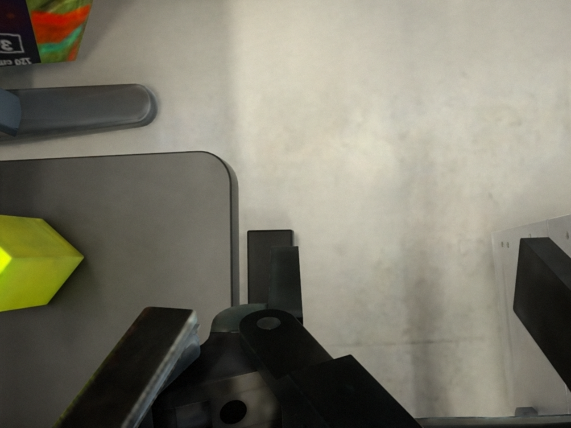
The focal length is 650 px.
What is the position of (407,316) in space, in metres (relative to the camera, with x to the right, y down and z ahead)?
(0.183, 0.154, 0.984)

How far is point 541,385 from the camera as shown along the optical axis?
2.334 feet

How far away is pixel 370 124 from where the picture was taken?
39.85 inches

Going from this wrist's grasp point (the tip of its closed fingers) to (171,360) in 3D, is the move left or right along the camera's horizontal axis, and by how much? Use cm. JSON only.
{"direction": "left", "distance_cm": 5.1}

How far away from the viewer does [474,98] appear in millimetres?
993

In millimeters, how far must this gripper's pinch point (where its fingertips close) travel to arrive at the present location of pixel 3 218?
183

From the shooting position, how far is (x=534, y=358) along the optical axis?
0.74 m

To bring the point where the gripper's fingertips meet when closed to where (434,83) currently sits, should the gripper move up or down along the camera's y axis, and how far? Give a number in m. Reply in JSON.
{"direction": "up", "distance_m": 0.216}

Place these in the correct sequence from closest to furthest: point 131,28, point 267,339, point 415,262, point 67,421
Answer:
1. point 67,421
2. point 267,339
3. point 415,262
4. point 131,28

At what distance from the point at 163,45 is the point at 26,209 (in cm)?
80.7

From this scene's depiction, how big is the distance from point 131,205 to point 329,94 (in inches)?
29.73

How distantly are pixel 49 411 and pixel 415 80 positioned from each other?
2.703 feet

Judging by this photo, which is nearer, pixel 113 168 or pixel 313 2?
pixel 113 168

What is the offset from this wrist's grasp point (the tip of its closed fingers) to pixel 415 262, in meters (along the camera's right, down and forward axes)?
(0.165, 0.059, 0.815)

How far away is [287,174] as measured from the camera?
40.34 inches

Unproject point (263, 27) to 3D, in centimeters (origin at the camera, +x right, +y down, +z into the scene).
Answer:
(-3.5, -30.0, 104.7)

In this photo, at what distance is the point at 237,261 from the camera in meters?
0.31

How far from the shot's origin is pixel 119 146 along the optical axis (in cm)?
106.7

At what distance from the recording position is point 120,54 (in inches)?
42.44

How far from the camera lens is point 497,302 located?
3.173 feet

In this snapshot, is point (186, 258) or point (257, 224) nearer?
point (186, 258)

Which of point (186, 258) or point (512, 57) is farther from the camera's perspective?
point (512, 57)

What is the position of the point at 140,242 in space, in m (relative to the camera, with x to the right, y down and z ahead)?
(-0.067, 0.013, 0.304)

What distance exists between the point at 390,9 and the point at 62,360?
2.812 feet

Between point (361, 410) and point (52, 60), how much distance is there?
1028 millimetres

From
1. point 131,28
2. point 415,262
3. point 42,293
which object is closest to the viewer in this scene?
point 42,293

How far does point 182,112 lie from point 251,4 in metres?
0.21
